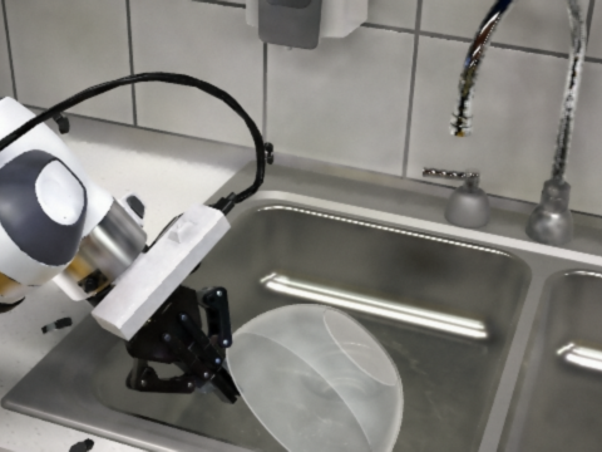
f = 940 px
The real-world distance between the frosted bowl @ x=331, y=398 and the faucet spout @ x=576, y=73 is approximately 46cm.
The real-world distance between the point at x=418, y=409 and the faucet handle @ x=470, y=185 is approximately 28cm.
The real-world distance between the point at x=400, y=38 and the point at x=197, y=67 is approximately 29cm.
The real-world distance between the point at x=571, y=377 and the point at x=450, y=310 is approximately 16cm.
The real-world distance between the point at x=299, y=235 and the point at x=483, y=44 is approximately 41cm.
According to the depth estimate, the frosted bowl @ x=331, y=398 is 85cm from the camera.
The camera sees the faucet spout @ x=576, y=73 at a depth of 102cm.
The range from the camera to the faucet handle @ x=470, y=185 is 112cm.
